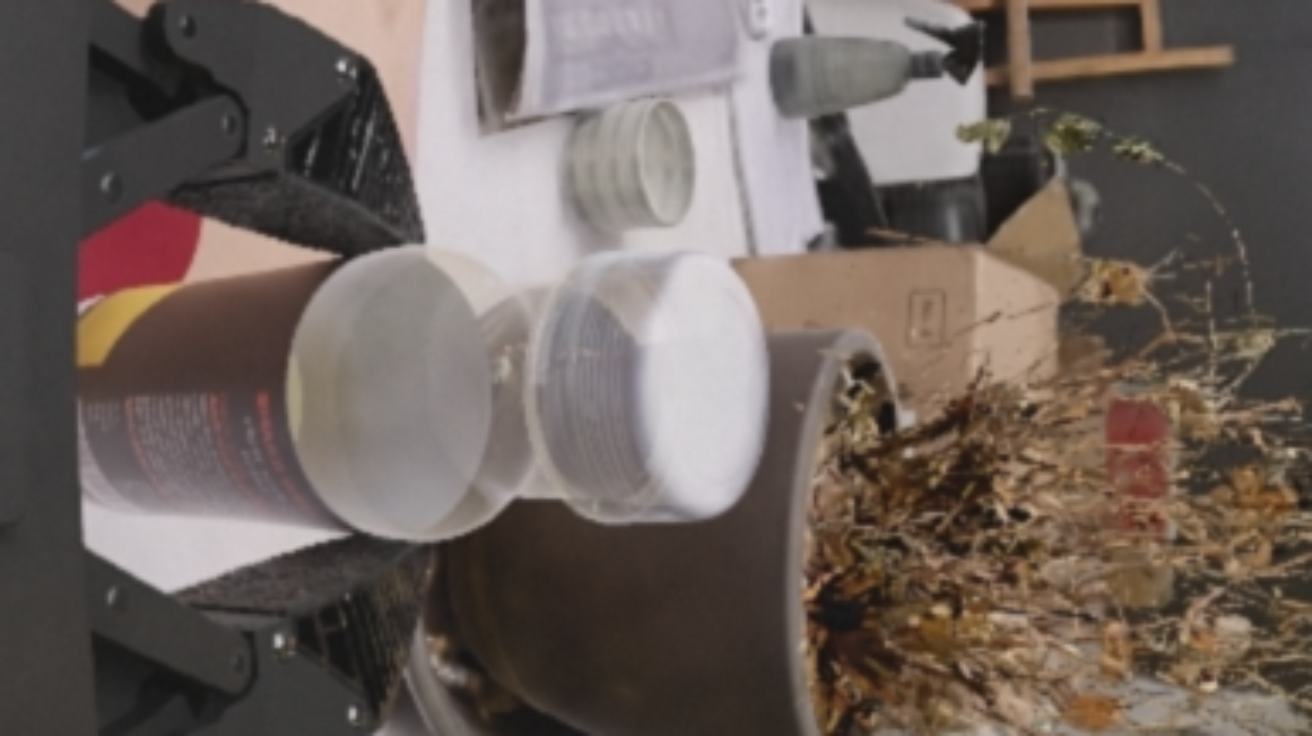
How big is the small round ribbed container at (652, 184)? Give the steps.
Physical size ≈ 8.1 cm
Edge pixels: (623, 101), (636, 230)
Size in the image = √((636 - 623)² + (230 - 101)²) = 130 px
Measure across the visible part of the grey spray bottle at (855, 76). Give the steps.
Physical size ≈ 13.7 cm
Edge pixels: (770, 76), (911, 76)
Size in the image = 911 - 770 = 141 px
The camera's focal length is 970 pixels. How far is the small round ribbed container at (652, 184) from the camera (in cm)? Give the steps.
Depth = focal length · physical size / size in the image = 970 · 8.1 / 130 = 60.4 cm
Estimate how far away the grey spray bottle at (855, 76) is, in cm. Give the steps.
Depth = focal length · physical size / size in the image = 970 · 13.7 / 141 = 94.2 cm
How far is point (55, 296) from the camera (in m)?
0.07
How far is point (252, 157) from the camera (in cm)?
11.4
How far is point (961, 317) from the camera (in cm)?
75.9
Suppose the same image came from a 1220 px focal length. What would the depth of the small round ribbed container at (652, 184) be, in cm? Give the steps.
Depth = focal length · physical size / size in the image = 1220 · 8.1 / 130 = 76.0 cm
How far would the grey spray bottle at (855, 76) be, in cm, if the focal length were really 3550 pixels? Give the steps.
Depth = focal length · physical size / size in the image = 3550 · 13.7 / 141 = 344.9 cm
